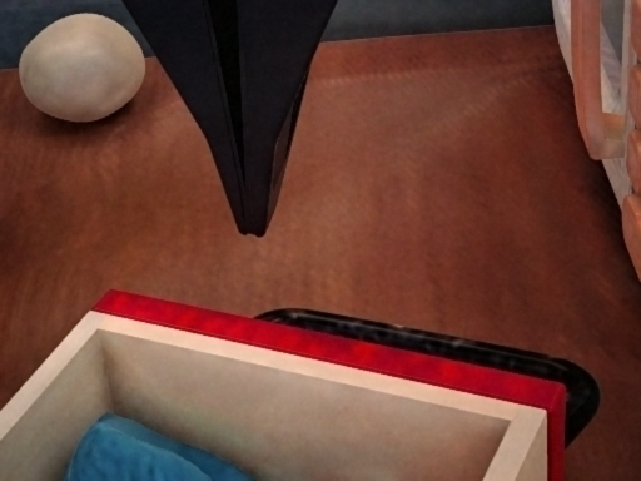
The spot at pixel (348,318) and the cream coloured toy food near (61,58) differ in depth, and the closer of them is the spot at pixel (348,318).
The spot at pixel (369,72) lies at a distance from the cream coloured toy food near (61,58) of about 12.6 centimetres.
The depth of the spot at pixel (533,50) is 63.2 centimetres.
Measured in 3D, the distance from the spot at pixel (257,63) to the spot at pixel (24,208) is 25.9 centimetres.
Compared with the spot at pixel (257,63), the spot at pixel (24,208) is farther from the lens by 24.0 centimetres.
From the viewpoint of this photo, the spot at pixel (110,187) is 56.8 centimetres away.
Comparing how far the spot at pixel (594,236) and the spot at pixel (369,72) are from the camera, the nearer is the spot at pixel (594,236).
